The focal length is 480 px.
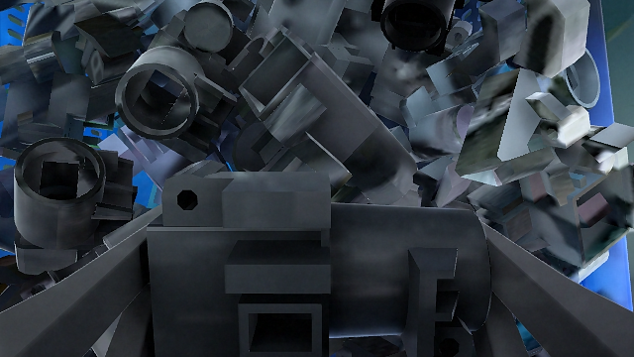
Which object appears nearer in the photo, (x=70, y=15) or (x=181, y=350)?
(x=181, y=350)

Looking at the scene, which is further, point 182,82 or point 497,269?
point 182,82

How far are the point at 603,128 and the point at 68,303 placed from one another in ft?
0.52

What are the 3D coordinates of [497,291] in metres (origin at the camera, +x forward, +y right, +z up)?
(0.096, 0.036, -0.022)

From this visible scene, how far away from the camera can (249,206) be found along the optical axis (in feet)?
0.26

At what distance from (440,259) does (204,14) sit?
0.14 m

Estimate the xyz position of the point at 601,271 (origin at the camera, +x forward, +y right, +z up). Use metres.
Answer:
(0.196, 0.116, -0.038)

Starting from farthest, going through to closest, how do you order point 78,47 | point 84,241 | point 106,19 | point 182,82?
point 78,47 > point 106,19 > point 84,241 > point 182,82

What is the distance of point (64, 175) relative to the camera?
17.7 centimetres

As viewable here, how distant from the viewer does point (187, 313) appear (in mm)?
98

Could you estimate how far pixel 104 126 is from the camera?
0.24 meters

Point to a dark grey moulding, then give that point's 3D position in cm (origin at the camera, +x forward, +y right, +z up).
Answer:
(172, 124), at (16.8, -5.0, 1.9)

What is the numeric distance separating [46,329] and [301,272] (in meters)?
0.04

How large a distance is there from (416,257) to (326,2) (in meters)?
0.13

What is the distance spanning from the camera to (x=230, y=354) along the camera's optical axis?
0.10 m

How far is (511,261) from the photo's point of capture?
0.09 meters

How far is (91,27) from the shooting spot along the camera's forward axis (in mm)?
195

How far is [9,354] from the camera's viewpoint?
6.1 centimetres
